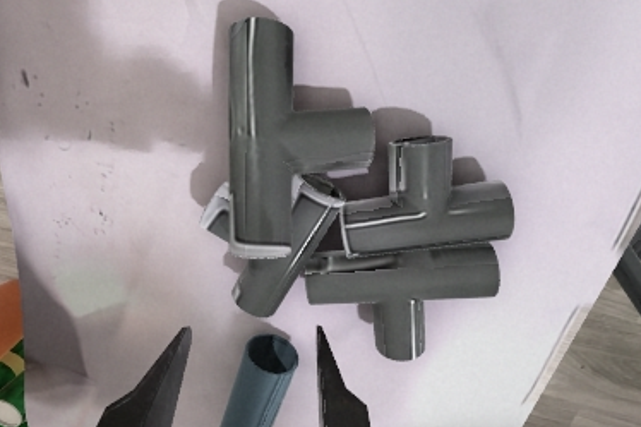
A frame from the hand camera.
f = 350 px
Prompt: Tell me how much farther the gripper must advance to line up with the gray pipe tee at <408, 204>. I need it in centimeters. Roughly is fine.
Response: The gripper's remaining advance to be level with the gray pipe tee at <408, 204> is 6cm.

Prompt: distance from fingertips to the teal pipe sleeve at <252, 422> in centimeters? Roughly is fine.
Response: The teal pipe sleeve is located 14cm from the end effector's fingertips.

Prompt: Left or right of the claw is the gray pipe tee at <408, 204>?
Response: With the gripper as reference, the gray pipe tee at <408, 204> sits to the right.

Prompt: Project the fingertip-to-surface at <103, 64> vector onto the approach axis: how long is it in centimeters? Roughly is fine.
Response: Moving straight along its axis, the tool tip reaches the level of the surface at <103, 64> after 13cm.

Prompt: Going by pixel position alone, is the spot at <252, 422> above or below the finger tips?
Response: The spot at <252, 422> appears below the finger tips in the camera image.

